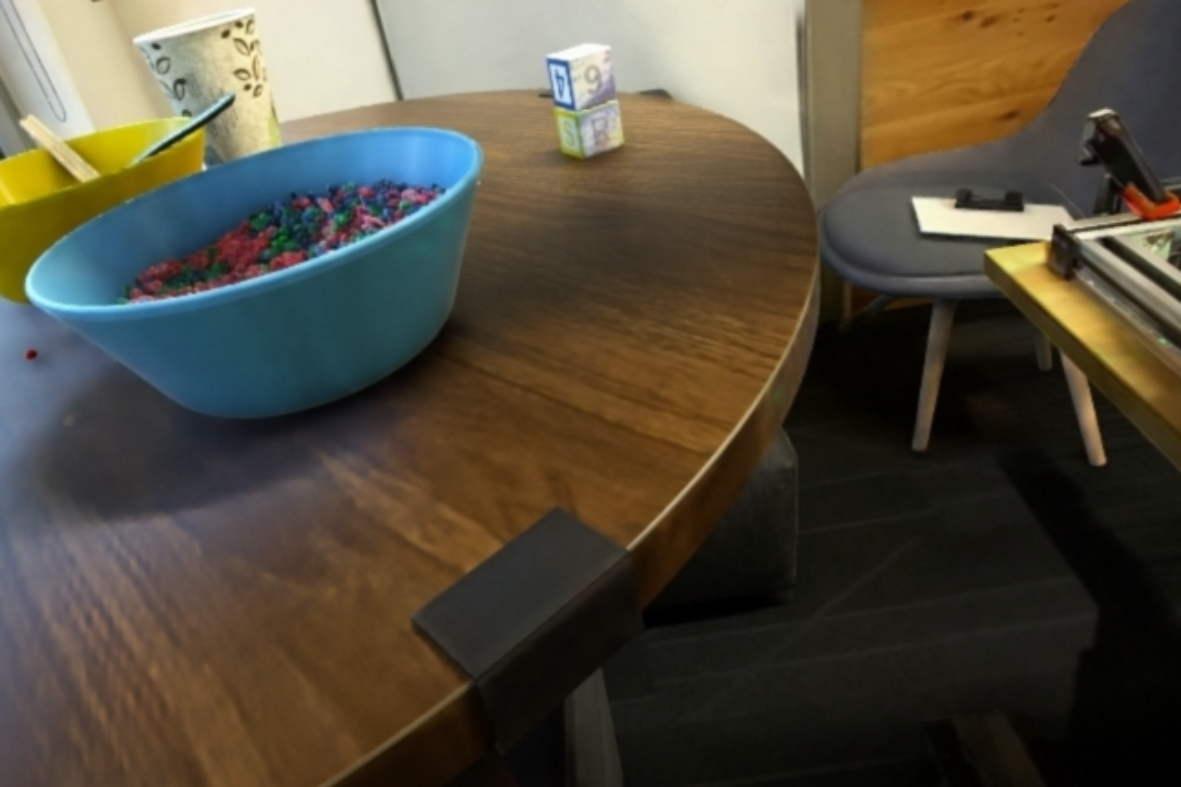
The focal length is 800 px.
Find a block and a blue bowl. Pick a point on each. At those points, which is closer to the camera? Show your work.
Block: pixel (601, 136), depth: about 48.7 cm
Blue bowl: pixel (225, 333), depth: about 24.7 cm
Depths: 24.7 < 48.7
Answer: blue bowl
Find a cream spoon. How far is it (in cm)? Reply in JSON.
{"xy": [61, 154], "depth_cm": 53.4}
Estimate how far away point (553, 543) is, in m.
0.208
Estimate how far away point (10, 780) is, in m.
0.183
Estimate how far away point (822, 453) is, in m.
1.762
